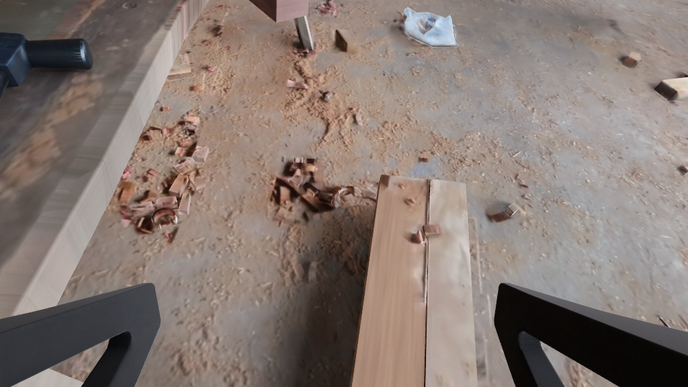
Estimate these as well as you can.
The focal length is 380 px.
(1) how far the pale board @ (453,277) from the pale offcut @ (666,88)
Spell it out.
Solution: One hundred thirty-one centimetres.
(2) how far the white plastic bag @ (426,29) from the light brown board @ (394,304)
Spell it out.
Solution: One hundred eleven centimetres.
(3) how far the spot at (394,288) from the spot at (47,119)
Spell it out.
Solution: Forty-eight centimetres.
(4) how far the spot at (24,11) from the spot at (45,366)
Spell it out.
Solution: Forty-five centimetres.
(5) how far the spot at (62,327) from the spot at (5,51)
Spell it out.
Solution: Thirty-three centimetres.
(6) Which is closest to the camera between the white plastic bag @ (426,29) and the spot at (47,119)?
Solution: The spot at (47,119).
